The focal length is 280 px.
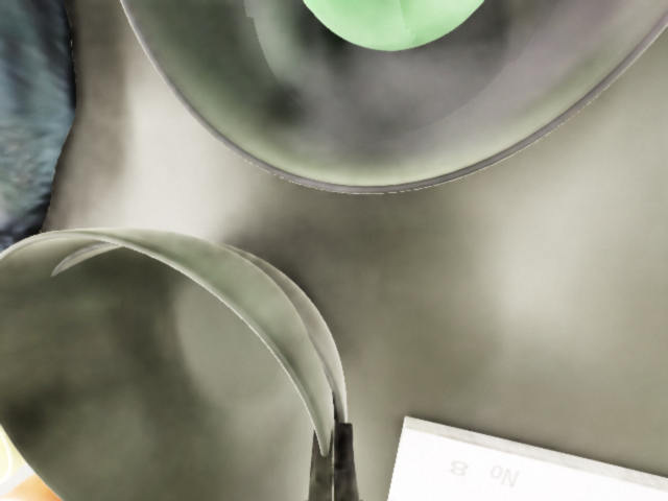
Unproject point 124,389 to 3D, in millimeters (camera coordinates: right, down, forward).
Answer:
(-132, 88, 179)

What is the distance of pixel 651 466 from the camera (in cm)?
16.7

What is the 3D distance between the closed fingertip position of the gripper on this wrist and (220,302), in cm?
9.5

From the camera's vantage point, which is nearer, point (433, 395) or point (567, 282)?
point (567, 282)

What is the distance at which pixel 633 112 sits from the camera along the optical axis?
12.6 centimetres

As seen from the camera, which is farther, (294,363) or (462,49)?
(462,49)

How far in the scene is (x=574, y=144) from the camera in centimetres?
13.3

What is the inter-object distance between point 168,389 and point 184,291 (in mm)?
74

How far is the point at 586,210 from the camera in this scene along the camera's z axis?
139 millimetres

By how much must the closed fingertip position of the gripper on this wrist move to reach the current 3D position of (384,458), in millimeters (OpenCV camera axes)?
(37, 75, 92)

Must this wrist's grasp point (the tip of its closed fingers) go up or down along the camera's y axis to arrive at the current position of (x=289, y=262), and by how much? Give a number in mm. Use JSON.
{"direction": "up", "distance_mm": 68}

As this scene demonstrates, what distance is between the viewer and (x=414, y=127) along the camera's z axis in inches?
5.18

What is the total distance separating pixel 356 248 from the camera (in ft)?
0.55

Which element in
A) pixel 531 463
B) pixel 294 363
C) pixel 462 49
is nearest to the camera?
pixel 294 363

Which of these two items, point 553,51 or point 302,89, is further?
point 302,89

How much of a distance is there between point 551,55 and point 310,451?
20.0 centimetres

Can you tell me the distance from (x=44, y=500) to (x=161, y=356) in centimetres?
9.2

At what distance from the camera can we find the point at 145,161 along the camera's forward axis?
180 millimetres

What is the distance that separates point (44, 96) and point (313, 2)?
0.17 meters

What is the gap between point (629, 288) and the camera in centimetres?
14.5

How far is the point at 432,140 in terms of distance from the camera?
0.12m

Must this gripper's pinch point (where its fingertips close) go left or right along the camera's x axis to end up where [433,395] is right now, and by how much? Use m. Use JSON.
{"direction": "right", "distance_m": 0.064}

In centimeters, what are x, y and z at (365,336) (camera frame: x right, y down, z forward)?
(2.0, 5.5, 18.2)

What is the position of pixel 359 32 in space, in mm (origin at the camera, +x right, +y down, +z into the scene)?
(9, -74, 96)

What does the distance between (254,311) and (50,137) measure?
189 mm

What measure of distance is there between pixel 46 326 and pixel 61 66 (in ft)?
0.48

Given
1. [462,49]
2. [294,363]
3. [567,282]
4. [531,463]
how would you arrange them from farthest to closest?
[531,463] > [567,282] > [462,49] > [294,363]
